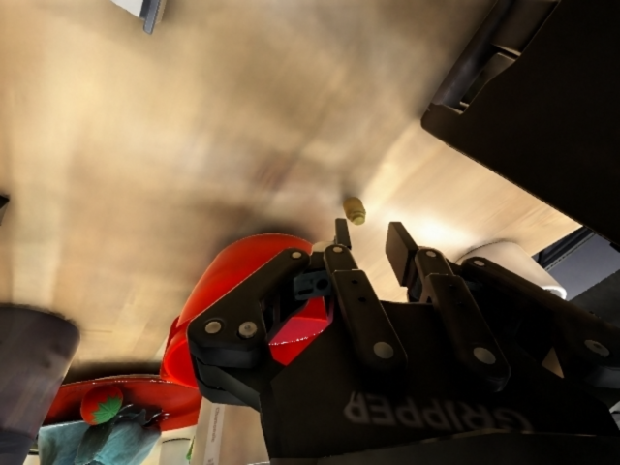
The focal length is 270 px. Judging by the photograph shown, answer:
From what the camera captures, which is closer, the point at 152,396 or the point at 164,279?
the point at 164,279

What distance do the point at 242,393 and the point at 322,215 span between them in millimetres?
145

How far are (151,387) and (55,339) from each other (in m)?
0.20

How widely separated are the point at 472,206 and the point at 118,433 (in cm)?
51.5

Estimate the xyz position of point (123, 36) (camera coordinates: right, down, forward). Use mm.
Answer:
(-81, -85, 116)

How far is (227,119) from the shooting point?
0.15m

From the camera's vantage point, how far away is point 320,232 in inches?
8.51

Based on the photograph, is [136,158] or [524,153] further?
[136,158]

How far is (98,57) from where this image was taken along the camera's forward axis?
4.71 inches

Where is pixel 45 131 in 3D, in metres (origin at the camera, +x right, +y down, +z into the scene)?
(-0.137, -0.052, 0.137)

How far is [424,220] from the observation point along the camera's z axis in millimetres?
224

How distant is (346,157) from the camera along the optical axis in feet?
0.56

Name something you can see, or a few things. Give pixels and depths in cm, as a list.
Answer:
- toy strawberry [110,398]: 33.4 cm

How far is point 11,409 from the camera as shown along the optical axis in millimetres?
192

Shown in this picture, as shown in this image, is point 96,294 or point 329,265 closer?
point 329,265

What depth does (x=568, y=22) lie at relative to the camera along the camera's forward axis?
0.304 ft

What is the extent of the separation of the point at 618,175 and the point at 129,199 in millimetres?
225

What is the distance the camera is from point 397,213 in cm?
21.4
